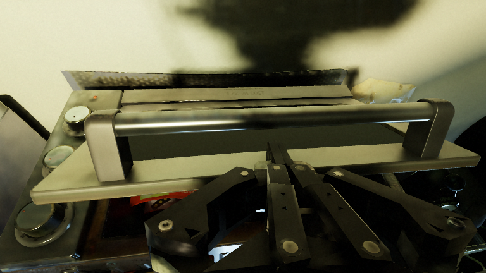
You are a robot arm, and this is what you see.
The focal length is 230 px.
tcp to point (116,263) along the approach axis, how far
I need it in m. 0.012 meters.
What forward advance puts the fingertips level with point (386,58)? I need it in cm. 25.1 centimeters.
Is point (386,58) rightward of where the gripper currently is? Yep.
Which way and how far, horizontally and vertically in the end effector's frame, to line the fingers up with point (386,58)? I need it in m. Right by 0.236 meters / up by 0.053 meters.
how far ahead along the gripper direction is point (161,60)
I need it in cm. 20.5 centimeters.
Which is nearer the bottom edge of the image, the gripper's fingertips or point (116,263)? Point (116,263).
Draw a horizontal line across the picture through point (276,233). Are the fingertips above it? Yep.
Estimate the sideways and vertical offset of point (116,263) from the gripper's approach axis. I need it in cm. Left by 14.3 centimeters / down by 12.1 centimeters.
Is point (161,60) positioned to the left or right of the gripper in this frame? Left.
